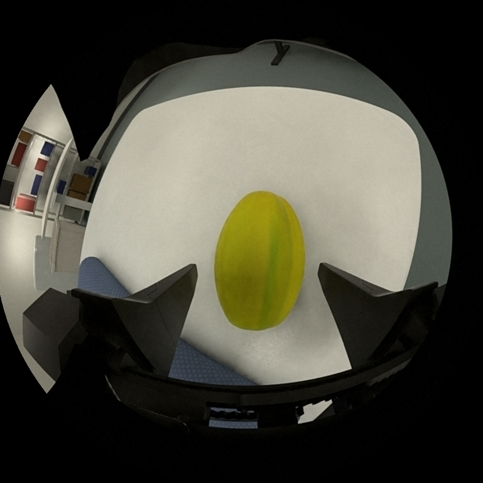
[INFO] the yellow starfruit - width (meters): 0.057
[INFO] sensor-to-yellow starfruit distance (meters): 0.092
